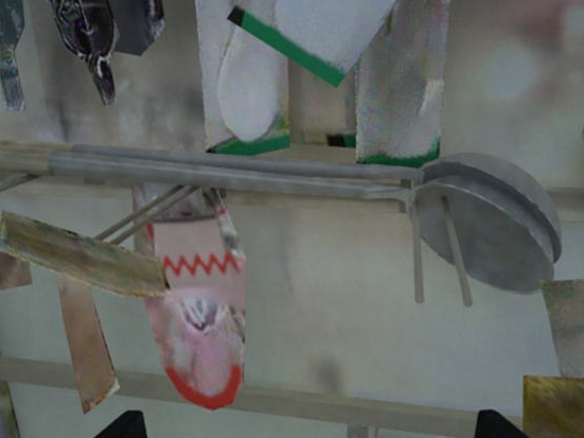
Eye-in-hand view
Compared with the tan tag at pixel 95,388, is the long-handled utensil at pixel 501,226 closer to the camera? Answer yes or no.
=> yes
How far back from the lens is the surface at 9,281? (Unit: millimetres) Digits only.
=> 514
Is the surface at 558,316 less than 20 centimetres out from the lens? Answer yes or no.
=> no
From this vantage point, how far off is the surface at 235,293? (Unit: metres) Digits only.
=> 0.521
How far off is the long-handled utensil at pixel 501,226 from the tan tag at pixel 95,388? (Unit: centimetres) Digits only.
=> 41.4
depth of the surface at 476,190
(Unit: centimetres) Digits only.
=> 39.9
